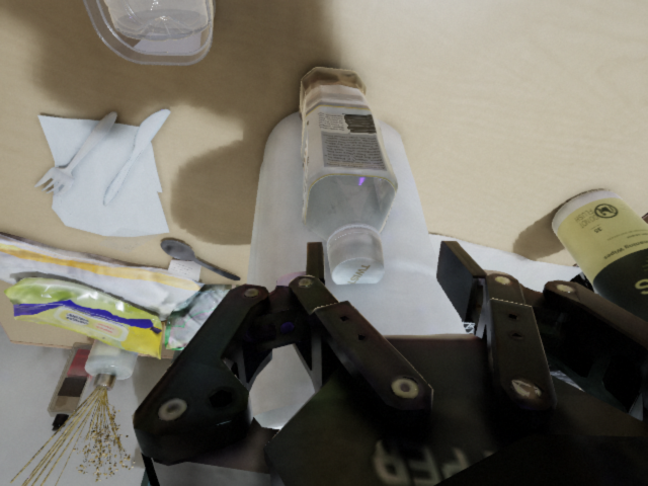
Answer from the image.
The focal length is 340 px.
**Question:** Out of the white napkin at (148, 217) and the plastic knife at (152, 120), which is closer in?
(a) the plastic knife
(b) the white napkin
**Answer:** (a) the plastic knife

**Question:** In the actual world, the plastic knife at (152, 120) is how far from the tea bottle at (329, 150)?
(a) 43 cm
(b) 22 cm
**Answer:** (b) 22 cm

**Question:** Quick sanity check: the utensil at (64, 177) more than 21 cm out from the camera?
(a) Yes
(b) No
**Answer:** (a) Yes

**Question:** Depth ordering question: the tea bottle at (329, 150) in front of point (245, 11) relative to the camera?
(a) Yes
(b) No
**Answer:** (a) Yes

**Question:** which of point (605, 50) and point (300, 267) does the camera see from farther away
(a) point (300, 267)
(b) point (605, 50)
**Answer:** (b) point (605, 50)

